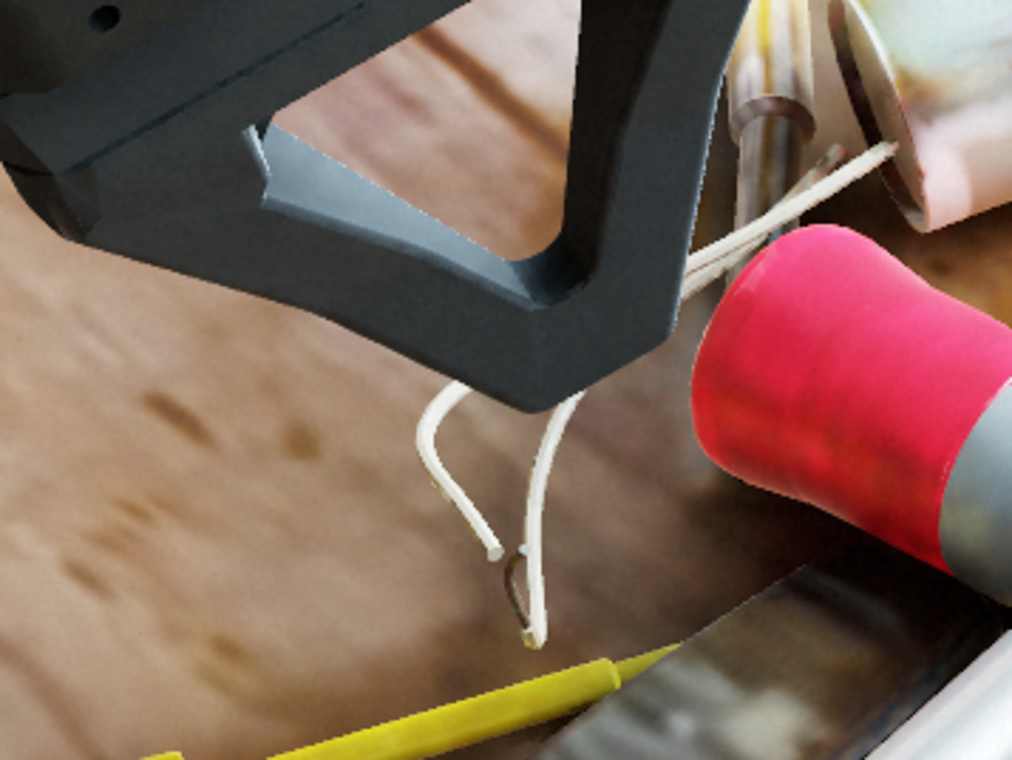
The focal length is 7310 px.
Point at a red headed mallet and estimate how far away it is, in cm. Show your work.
Location: (891, 440)
Edge pixels: (835, 515), (941, 292)
Span in the image = √((941 - 835)² + (515 - 292)²) = 247 px
Real span ≈ 2.3 cm
Depth = focal length · real span / span in the image = 7310 · 2.3 / 247 = 68.1 cm
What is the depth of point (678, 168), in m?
0.585
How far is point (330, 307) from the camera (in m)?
0.577
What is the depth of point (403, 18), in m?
0.539
